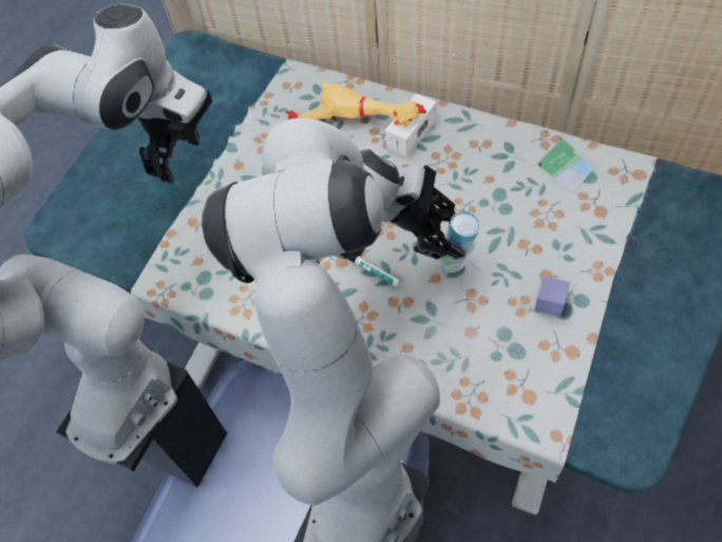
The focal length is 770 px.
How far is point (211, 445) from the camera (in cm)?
176.7
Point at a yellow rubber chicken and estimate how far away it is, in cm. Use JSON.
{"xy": [350, 104], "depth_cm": 174.6}
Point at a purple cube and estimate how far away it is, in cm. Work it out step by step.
Pixel: (550, 300)
Edge pixels: (547, 313), (556, 279)
Size in pixels = √((556 − 547)² + (313 − 279)²) = 35 px
True size ≈ 7.0 cm
Depth = focal length × true size / size in pixels = 770 × 7.0 / 35 = 154.0 cm
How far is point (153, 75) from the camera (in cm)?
116.4
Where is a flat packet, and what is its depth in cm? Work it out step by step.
Pixel: (577, 168)
Edge pixels: (549, 151), (582, 180)
Size in pixels = √((582 − 549)² + (180 − 151)²) = 44 px
True size ≈ 10.1 cm
Depth = focal length × true size / size in pixels = 770 × 10.1 / 44 = 176.8 cm
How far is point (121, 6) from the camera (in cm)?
111.8
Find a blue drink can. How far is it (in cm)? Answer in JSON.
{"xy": [463, 237], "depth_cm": 141.2}
